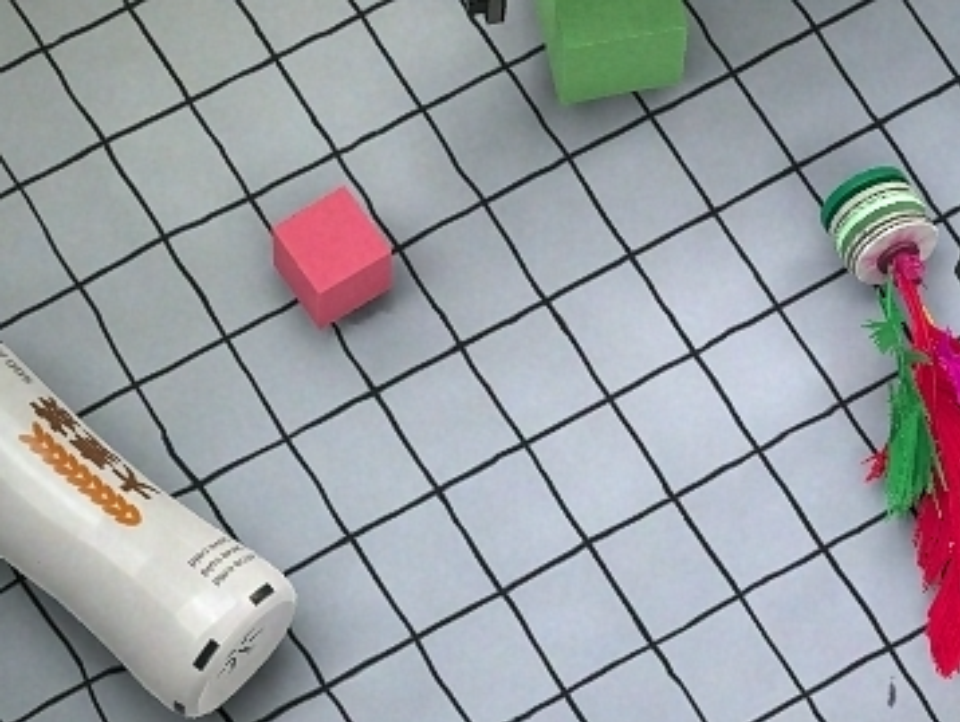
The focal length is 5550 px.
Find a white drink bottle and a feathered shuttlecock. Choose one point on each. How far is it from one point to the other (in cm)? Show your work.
White drink bottle: pixel (170, 594), depth ≈ 204.7 cm
Feathered shuttlecock: pixel (883, 218), depth ≈ 215.1 cm
Difference across the image ≈ 30.0 cm
Depth difference = 215.1 - 204.7 = 10.4 cm
Distance = √(difference across the image² + depth difference²) = √(30.0² + 10.4²) = 31.8 cm
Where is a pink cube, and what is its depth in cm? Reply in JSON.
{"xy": [336, 261], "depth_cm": 213.1}
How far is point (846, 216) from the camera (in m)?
2.160
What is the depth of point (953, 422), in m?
2.138
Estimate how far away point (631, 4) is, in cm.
216.2
